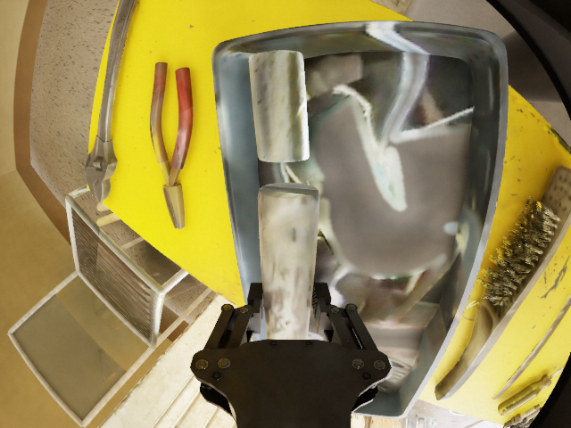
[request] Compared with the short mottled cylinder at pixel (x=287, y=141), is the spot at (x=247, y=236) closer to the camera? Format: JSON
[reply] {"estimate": false}
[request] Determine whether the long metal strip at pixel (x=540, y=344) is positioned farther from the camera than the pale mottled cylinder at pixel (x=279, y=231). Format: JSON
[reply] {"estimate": true}
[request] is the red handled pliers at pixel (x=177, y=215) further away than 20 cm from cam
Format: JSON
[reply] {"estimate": true}
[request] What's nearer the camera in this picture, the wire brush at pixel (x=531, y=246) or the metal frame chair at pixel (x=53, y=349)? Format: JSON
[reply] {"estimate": "wire brush"}
